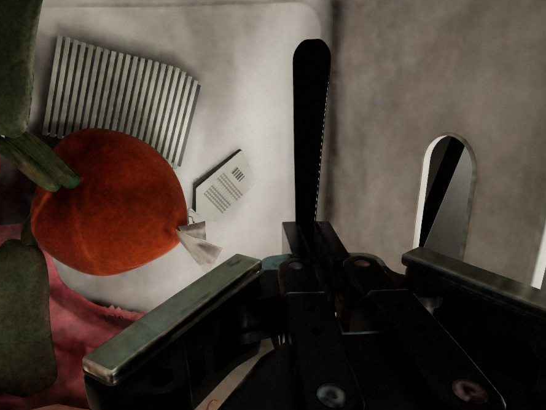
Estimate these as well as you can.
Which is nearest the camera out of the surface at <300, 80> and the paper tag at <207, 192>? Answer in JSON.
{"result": "surface at <300, 80>"}

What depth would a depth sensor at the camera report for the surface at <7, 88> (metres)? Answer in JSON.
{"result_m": 0.156}

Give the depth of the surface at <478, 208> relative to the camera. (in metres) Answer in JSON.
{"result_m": 0.180}

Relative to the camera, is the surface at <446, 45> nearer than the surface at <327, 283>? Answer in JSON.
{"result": false}

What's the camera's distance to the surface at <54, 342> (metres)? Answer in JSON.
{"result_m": 0.226}

